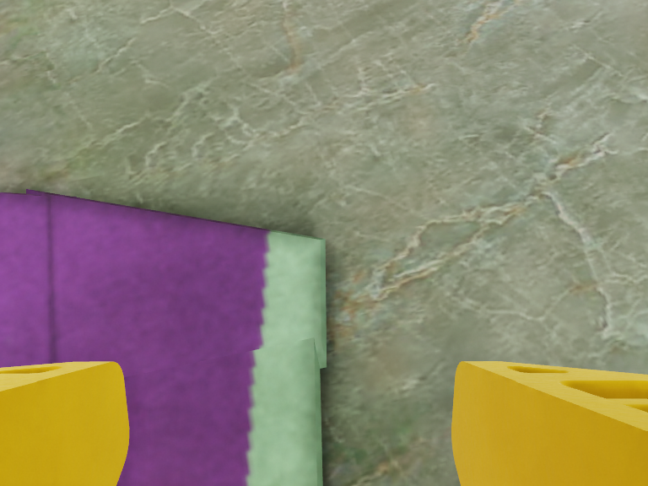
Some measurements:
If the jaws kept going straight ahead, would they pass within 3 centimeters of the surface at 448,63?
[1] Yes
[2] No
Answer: [2] No
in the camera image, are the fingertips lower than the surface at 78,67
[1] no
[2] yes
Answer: [2] yes
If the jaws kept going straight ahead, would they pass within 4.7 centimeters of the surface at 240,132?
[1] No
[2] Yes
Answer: [2] Yes
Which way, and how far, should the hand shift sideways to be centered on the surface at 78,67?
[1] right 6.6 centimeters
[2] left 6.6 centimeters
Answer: [2] left 6.6 centimeters
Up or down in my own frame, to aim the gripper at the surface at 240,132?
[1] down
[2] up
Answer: [2] up
